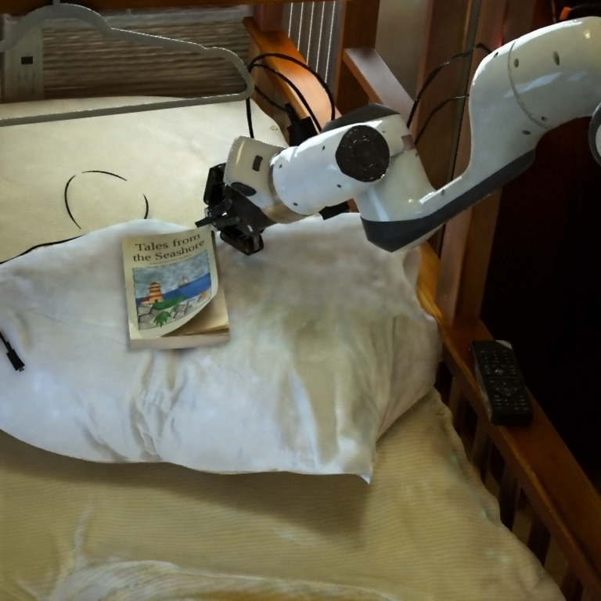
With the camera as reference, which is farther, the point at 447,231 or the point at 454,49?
the point at 454,49

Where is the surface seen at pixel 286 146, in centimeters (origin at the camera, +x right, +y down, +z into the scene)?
(-2.4, -27.1, 268.4)

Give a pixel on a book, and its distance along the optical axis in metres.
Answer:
(179, 275), 1.975 metres

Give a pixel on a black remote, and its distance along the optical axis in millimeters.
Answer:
(512,394), 1934 millimeters

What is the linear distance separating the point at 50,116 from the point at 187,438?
1.467ft

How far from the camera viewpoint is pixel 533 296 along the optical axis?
117.60 inches

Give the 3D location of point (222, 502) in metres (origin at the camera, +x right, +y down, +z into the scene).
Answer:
(-0.099, 0.257, 1.938)

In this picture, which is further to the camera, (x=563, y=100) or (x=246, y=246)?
(x=246, y=246)

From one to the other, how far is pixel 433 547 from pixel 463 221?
0.44m

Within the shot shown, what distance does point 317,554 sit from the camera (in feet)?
6.07

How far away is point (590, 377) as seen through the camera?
3032 mm

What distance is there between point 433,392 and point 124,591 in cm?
61.0

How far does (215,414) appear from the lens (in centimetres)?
190.0

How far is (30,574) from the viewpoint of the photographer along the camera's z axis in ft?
5.79

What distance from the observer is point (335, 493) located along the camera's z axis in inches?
76.80

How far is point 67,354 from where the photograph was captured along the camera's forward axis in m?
1.91

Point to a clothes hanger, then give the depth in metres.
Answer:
[84, 16], 1.685 metres

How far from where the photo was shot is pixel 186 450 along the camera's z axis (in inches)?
75.66

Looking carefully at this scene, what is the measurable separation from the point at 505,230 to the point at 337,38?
513 millimetres
